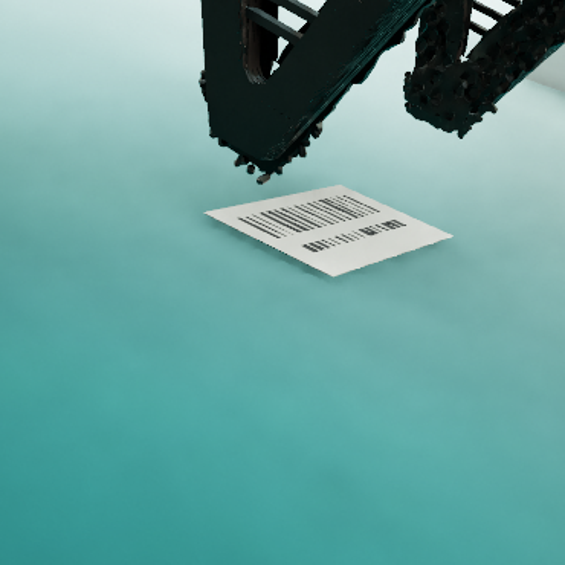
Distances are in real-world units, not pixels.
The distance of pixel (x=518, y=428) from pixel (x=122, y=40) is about 24 centimetres.
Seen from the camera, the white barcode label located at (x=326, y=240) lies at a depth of 23 centimetres.
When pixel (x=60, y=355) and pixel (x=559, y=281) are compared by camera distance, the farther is pixel (x=559, y=281).
